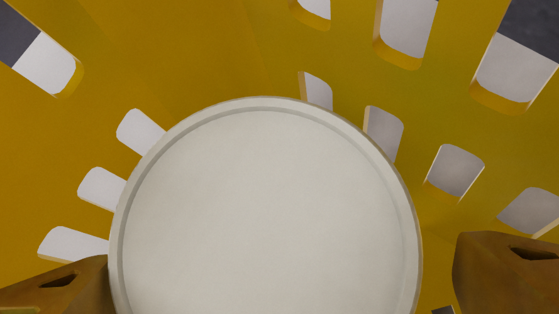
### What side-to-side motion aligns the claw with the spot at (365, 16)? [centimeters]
1.0 cm to the right

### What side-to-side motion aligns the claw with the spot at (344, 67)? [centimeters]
1.0 cm to the right

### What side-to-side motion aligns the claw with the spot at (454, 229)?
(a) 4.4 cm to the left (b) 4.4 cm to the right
(b) 4.4 cm to the right

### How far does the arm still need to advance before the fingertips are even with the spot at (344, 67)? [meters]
0.016 m

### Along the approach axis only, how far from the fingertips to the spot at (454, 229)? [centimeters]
2.3 cm

